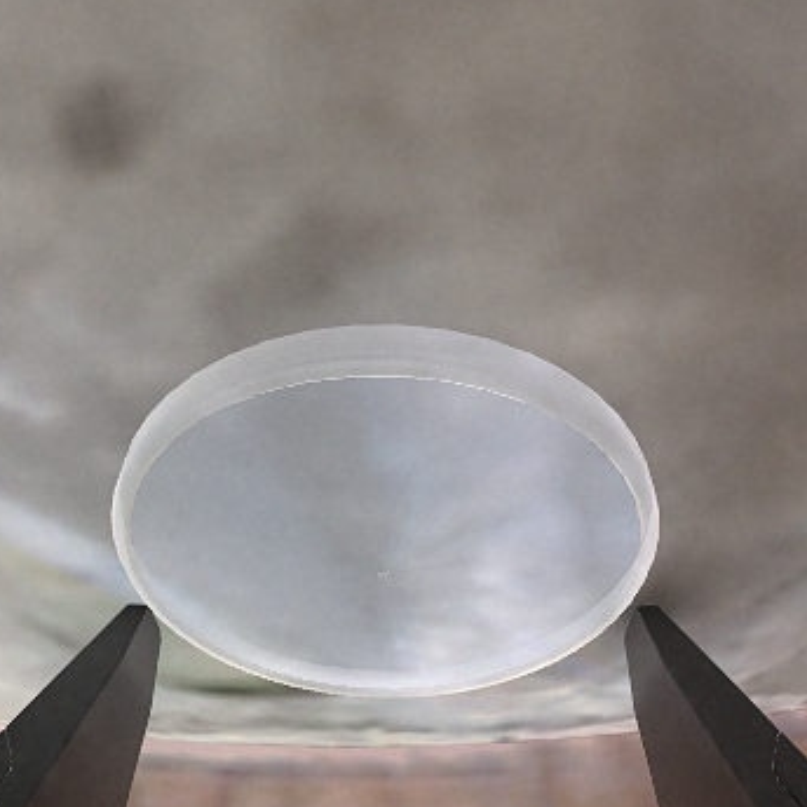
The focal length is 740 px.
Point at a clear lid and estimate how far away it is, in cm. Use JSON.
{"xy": [341, 463], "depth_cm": 9.1}
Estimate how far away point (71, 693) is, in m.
0.098
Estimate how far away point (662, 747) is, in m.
0.107
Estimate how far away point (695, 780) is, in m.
0.095
